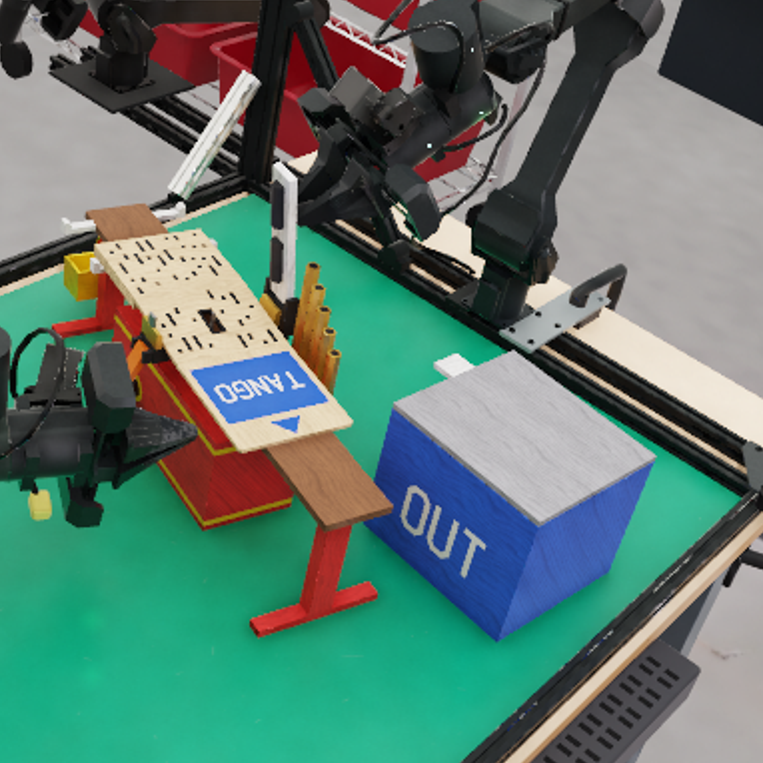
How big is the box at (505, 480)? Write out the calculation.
Physical span ≈ 21.5 cm
Endpoints: (430, 582), (571, 393)
Span in pixels = sqrt((571 - 430)^2 + (582 - 393)^2) = 236 px
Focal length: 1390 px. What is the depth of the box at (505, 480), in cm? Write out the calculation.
Distance = focal length * physical span / span in pixels = 1390 * 21.5 / 236 = 126.6 cm
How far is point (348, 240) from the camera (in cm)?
166.6
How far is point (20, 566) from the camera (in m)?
1.182
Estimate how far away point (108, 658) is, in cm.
112.4
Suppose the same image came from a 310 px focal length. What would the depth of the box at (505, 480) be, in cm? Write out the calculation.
Distance = focal length * physical span / span in pixels = 310 * 21.5 / 236 = 28.2 cm
